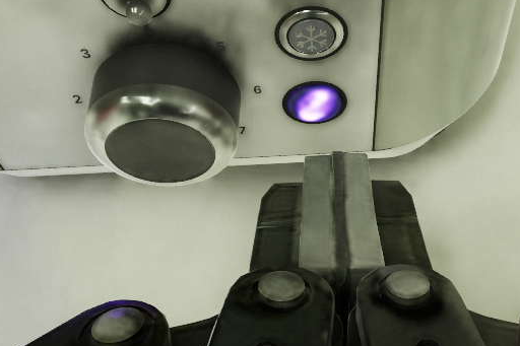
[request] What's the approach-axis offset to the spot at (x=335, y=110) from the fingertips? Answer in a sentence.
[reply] In the gripper's forward direction, the gap from the tips to the spot at (x=335, y=110) measures 1 centimeter.
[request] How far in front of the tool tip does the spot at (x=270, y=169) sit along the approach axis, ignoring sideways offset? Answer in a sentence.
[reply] Depth-wise, along the approach, the spot at (x=270, y=169) lies in front of the fingers by 4 centimeters.
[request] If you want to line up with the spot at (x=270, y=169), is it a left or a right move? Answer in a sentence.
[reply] To grasp the spot at (x=270, y=169), the jaws have to slide left.
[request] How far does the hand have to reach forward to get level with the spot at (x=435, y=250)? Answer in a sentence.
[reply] The gripper's remaining advance to be level with the spot at (x=435, y=250) is 2 centimeters.
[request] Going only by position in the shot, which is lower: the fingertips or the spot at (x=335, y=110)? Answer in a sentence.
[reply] The fingertips are lower in the shot.
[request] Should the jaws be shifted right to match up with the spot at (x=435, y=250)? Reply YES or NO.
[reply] YES
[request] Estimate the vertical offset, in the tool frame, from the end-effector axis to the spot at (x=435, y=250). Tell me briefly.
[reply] It's 3 centimeters down in the gripper's frame.
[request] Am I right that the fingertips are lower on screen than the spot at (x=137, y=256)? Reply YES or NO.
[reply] NO.
